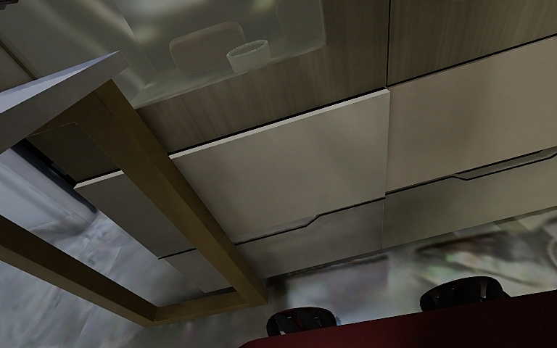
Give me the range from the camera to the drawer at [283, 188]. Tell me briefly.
Maybe 48.7 centimetres.
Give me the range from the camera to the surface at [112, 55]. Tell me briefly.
Maybe 28.0 centimetres.
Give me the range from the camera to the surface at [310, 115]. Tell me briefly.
Maybe 39.0 centimetres.
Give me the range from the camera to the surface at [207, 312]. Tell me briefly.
Maybe 73.6 centimetres.
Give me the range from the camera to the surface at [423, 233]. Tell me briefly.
Maybe 68.8 centimetres.
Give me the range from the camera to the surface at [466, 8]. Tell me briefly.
Maybe 32.7 centimetres.
